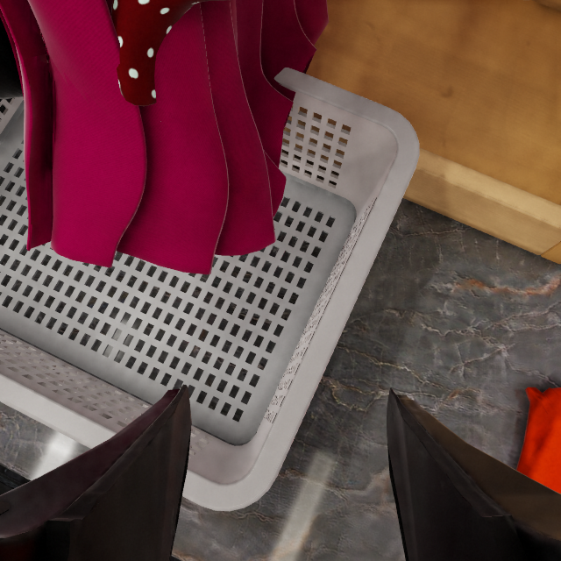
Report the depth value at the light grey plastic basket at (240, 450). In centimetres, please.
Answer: 37.8 centimetres.
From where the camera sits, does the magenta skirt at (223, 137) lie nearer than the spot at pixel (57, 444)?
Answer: Yes.
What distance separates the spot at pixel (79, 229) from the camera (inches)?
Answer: 10.2 inches.
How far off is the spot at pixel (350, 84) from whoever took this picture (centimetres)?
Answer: 47.3 centimetres.
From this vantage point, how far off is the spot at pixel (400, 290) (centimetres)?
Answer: 43.4 centimetres.
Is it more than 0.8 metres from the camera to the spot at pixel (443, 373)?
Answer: No.
